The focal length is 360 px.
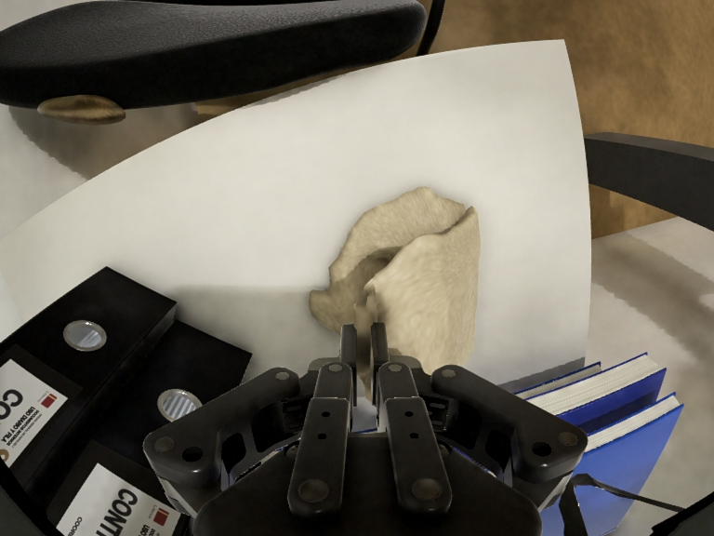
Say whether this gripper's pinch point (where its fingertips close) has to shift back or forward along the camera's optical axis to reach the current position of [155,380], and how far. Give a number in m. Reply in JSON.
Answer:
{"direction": "forward", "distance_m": 0.033}

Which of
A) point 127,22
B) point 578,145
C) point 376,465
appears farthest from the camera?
point 127,22

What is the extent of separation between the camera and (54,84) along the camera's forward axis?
0.162 meters

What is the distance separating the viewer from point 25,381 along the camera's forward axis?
12.6 cm

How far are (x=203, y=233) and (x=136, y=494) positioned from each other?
0.176 m

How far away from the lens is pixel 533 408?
0.095 m

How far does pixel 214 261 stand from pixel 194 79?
0.423ft

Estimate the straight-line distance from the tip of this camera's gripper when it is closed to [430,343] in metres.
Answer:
0.041

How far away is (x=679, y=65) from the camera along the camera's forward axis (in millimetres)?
725

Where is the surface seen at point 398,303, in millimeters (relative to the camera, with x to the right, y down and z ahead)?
(20, 17, 171)

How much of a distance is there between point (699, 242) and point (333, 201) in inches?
47.06

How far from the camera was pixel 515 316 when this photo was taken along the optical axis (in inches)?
10.40

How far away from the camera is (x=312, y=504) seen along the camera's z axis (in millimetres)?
63

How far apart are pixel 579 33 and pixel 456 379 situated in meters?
1.127

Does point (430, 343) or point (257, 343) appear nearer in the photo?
point (430, 343)

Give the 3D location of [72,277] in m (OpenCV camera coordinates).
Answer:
(-0.258, 0.009, 0.252)

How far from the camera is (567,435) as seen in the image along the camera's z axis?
0.266 feet

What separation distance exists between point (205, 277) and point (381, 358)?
173 mm

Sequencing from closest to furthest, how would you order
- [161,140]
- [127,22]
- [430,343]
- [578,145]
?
[430,343]
[578,145]
[127,22]
[161,140]

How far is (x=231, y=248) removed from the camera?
243 millimetres

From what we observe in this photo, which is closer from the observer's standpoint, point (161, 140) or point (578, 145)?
point (578, 145)

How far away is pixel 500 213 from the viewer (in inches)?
9.17

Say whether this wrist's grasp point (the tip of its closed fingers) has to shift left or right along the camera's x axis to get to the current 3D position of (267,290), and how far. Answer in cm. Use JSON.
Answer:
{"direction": "left", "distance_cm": 6.9}

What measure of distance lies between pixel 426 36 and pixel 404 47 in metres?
0.367

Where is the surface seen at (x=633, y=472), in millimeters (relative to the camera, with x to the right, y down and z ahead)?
(238, 175, 205)

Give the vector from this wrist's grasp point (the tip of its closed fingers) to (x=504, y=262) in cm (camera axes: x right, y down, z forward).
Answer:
(10.5, -3.9, 7.7)

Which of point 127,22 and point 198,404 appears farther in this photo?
point 127,22
